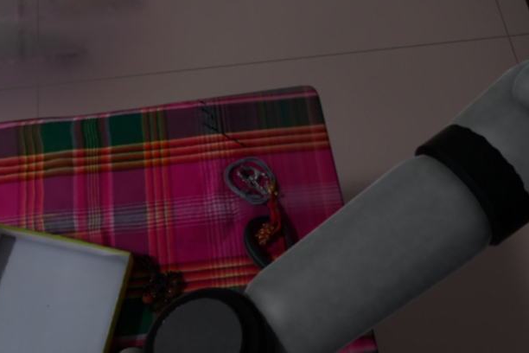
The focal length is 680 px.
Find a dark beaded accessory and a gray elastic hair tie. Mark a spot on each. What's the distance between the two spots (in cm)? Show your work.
Dark beaded accessory: at (169, 289), depth ≈ 70.2 cm
Gray elastic hair tie: at (244, 196), depth ≈ 74.0 cm
Difference in the image plane ≈ 12.2 cm
Depth difference = 74.0 - 70.2 = 3.8 cm
Straight-line distance = √(difference in the image plane² + depth difference²) = √(12.2² + 3.8²) = 12.8 cm
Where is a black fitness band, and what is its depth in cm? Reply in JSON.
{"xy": [258, 256], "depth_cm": 70.5}
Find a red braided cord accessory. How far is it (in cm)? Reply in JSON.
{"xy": [267, 232], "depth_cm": 71.6}
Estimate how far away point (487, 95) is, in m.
0.354
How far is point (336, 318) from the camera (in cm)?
31.9
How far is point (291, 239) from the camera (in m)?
0.715
